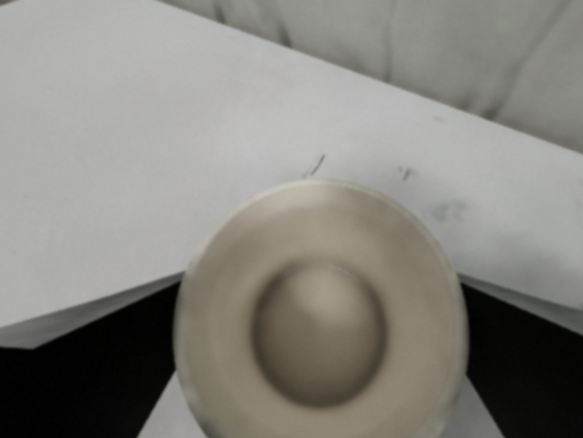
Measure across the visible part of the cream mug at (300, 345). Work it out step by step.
Physical size ≈ 7.3 cm
Endpoints: (179, 291), (450, 414)
Size in the image = √((450 - 179)² + (414 - 291)²) = 298 px
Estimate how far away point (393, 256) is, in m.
0.096
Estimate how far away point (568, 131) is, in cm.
19.8
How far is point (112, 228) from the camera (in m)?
0.166
